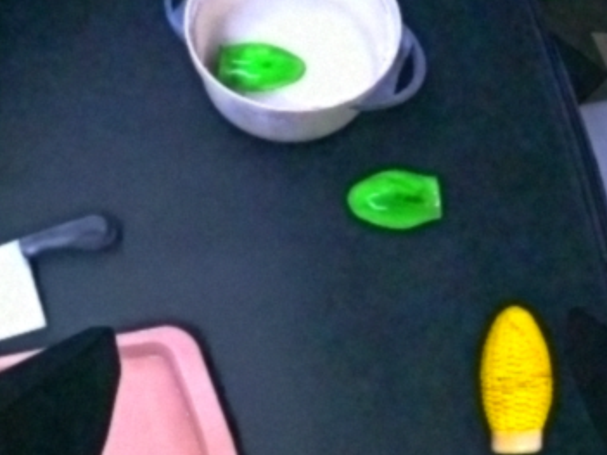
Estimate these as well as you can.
> What distance is the spot at (588, 367) from the camera at (cm)?
9.9 cm
> Judging from the image, how far is the green leaf at pixel (402, 192) from the toy pot at pixel (357, 6) (cm)?
11.7 cm
> Ranking the toy corn cob at pixel (516, 419) and the toy pot at pixel (357, 6) by distance from the camera, which comes out farther?
the toy pot
> Find the depth of the green leaf at pixel (402, 192). Answer in cm.
33.3 cm
> Camera distance of the spot at (16, 18) (cm)?
36.2 cm
> Checking: how far is the spot at (76, 241) from my camera right now (cm)?
31.0 cm
> Give me the range from the camera to the spot at (388, 54). Answer in cm.
31.1 cm
> Estimate depth: the spot at (405, 383). Answer in cm.
31.5 cm
